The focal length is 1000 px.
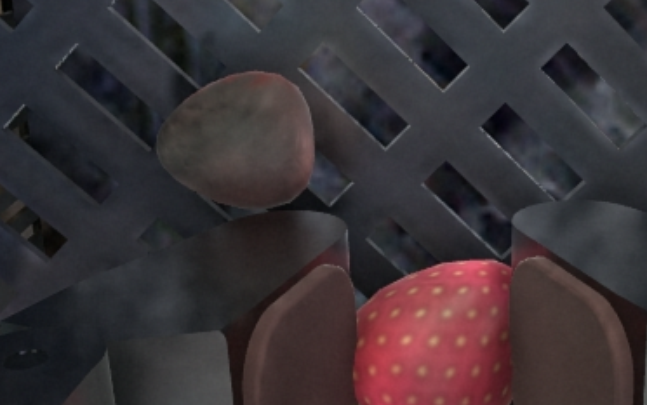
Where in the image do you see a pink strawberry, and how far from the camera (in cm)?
(414, 329), 14.9 cm

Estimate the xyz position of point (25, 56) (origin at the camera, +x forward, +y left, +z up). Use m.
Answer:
(0.175, 0.050, 0.025)

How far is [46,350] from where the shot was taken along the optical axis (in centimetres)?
11.6

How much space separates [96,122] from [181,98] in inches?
0.61

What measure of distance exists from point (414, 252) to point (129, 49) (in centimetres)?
29.3

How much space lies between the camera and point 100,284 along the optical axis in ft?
0.456

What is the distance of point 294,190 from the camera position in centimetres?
16.1

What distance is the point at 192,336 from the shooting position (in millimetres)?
122

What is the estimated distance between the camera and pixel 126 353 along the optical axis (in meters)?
0.121

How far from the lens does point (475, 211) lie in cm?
44.5

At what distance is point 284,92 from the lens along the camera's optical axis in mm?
158

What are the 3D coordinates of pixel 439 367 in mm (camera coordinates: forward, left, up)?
(147, -17, -24)

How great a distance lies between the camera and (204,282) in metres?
0.137

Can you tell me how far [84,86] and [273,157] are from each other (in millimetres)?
304

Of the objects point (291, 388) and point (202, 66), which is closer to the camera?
point (291, 388)

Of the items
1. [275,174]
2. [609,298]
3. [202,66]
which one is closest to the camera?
[609,298]

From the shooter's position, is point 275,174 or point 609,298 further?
point 275,174

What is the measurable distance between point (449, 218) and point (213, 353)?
6.9 cm
